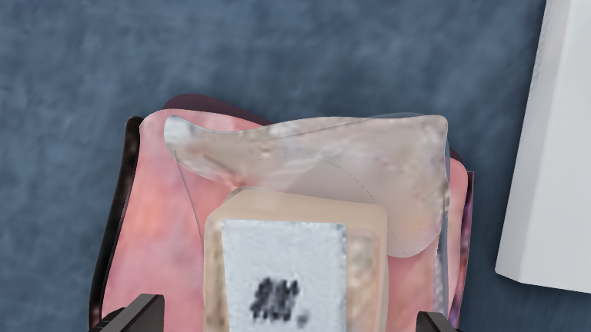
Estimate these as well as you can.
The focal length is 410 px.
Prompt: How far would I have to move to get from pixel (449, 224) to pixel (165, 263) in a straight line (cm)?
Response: About 13.9cm.

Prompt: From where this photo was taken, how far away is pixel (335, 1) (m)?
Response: 0.219m, roughly.

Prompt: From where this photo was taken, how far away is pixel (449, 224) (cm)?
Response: The camera is 19.6cm from pixel (449, 224).

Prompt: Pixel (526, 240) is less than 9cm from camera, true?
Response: No.

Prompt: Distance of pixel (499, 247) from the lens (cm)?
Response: Pixel (499, 247) sits about 21.7cm away.

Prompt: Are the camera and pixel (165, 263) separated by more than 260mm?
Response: No.

